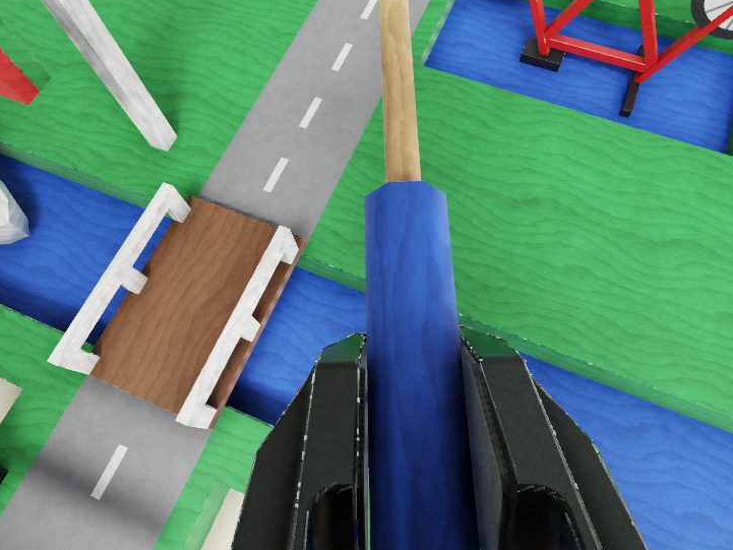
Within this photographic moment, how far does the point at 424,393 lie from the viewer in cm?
8.1

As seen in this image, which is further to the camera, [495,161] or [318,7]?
[318,7]

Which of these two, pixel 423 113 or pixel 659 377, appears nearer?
pixel 659 377

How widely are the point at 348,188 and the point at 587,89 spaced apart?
146 millimetres

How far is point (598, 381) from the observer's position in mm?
206

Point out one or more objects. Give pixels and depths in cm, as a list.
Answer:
- bicycle (727, 15): 20.5 cm
- boat hook (408, 374): 8.2 cm

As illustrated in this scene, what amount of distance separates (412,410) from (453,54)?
0.24 metres

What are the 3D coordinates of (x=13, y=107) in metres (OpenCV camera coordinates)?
(-0.186, -0.088, 0.251)

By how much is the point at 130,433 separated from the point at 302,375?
72mm

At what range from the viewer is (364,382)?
0.244ft

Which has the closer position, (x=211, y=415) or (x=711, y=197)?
(x=211, y=415)

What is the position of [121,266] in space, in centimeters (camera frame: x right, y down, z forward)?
(-9.6, -0.3, 18.6)

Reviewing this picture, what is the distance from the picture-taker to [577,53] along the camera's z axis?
250 mm

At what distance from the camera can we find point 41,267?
23.8cm

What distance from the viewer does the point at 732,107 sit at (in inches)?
9.74

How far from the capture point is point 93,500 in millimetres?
179

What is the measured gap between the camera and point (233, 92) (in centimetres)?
24.9

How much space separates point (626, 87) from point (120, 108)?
0.888ft
